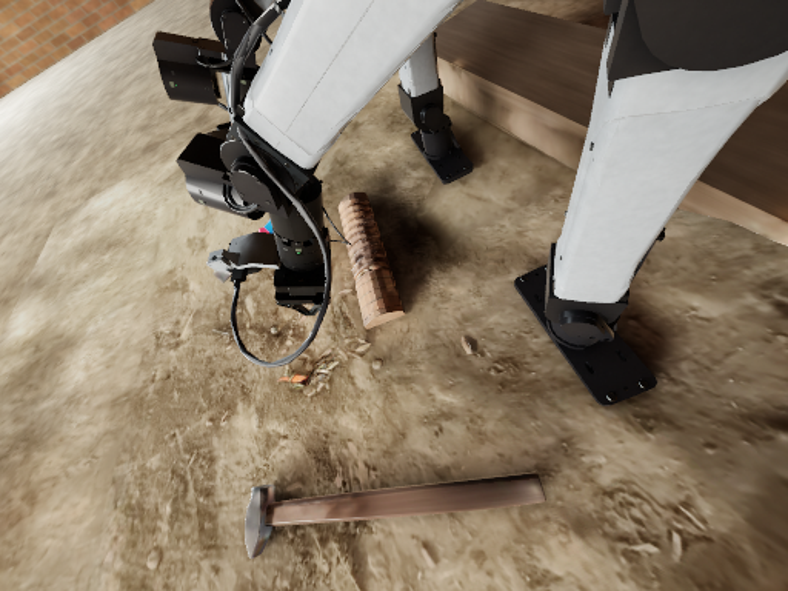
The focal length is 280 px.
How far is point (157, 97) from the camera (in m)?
1.503
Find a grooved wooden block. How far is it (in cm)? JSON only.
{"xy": [376, 296], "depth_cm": 47.4}
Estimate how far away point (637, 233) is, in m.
0.182
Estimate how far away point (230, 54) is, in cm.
35.9
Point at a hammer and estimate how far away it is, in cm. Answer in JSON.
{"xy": [316, 508], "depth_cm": 36.4}
